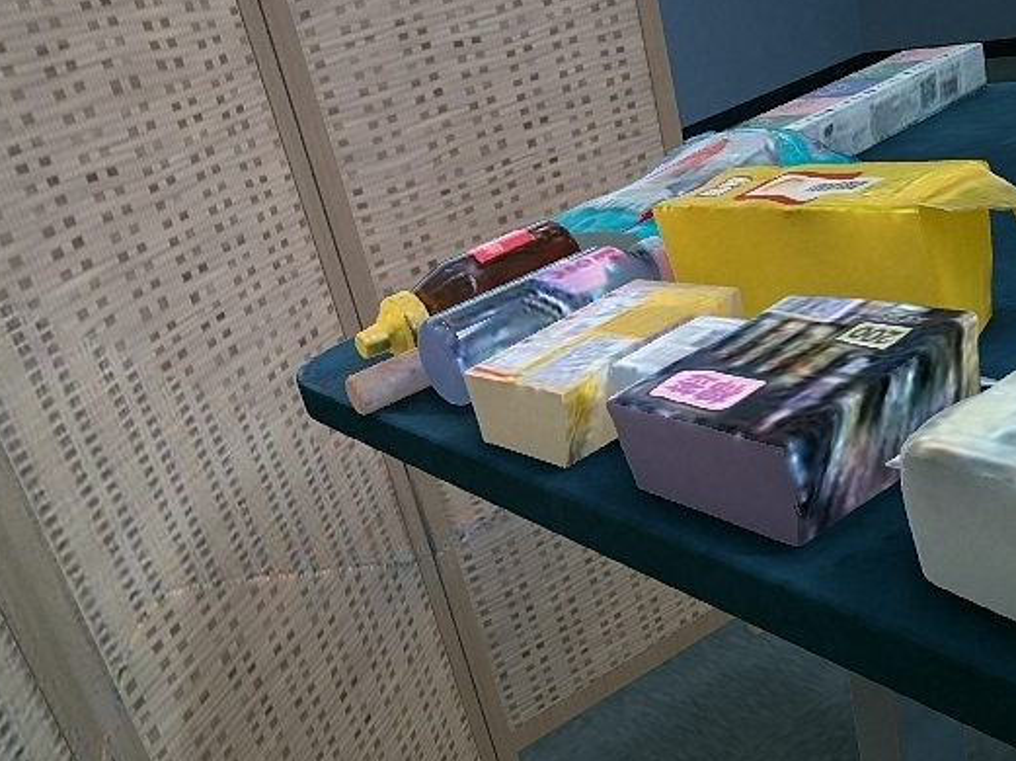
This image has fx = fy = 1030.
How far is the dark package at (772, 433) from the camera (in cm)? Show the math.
Physical size ≈ 14.3 cm
Endpoints: (661, 496), (976, 318)
Size in the image = √((976 - 661)² + (496 - 318)²) = 362 px
Distance = focal length × physical size / size in the image = 1030 × 14.3 / 362 = 40.7 cm
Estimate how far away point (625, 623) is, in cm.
143.6
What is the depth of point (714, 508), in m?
0.407
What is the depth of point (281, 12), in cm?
104.4
